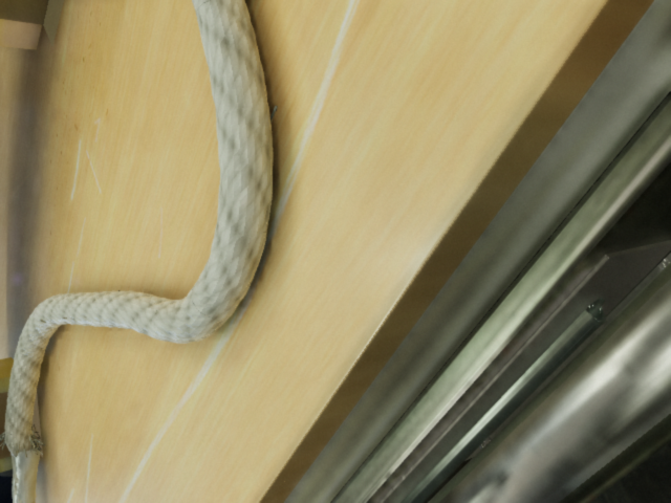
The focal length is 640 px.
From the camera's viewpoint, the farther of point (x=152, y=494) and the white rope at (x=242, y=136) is point (x=152, y=494).
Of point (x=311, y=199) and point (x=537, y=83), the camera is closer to point (x=537, y=83).
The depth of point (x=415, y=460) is 11 inches.
